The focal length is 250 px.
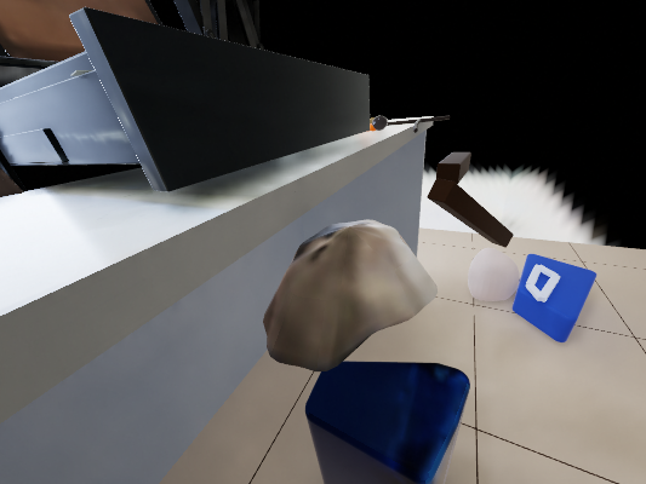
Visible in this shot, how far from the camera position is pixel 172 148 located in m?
0.122

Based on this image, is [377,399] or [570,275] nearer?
[377,399]

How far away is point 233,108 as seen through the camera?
149 mm

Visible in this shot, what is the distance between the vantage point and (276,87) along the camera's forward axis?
0.584ft

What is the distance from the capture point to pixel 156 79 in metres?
0.113

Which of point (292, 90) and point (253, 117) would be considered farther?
point (292, 90)

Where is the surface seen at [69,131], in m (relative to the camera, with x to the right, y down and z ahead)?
(-0.148, -0.065, 0.154)

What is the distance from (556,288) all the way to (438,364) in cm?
89.8

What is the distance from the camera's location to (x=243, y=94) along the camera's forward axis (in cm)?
15.3

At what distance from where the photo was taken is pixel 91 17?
93 mm

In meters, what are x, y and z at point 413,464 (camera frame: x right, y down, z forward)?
(0.133, 0.319, 0.347)

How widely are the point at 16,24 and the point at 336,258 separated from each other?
14.19 inches

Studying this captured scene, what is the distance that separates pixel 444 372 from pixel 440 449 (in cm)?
13.0

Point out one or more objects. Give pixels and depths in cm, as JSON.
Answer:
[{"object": "black cash drawer", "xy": [52, 119], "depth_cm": 15.6}, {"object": "blue block", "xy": [546, 283], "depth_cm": 100.1}]

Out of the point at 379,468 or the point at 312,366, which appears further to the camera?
the point at 379,468

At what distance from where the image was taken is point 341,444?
16.10 inches

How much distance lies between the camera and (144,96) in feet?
0.360

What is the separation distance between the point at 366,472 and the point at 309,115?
1.765 ft
